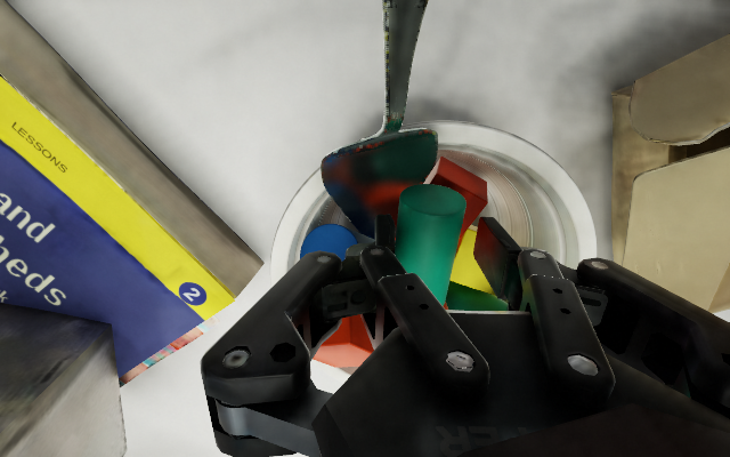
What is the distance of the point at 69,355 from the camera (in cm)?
17.8

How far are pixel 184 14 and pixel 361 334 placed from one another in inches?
6.99

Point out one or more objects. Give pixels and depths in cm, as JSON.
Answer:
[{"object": "metal utensil", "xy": [357, 179], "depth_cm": 15.0}]

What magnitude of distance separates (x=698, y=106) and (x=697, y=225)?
54 millimetres

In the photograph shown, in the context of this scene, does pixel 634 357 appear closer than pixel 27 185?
Yes

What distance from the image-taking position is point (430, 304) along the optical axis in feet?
0.295

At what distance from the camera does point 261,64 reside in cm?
18.8

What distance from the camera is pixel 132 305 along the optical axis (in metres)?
0.195

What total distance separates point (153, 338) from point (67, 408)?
0.152 feet

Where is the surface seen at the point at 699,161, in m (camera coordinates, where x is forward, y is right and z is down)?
(0.136, 0.127, -0.025)

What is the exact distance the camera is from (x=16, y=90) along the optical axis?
15.3 centimetres

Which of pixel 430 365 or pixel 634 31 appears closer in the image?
pixel 430 365

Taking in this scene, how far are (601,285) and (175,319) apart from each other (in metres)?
0.202

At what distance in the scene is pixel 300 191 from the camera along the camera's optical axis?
0.501 feet

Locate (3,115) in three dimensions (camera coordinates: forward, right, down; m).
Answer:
(0.156, -0.157, -0.049)

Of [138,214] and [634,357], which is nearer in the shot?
[634,357]

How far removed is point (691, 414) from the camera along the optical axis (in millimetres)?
71

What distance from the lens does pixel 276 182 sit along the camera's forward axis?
0.214m
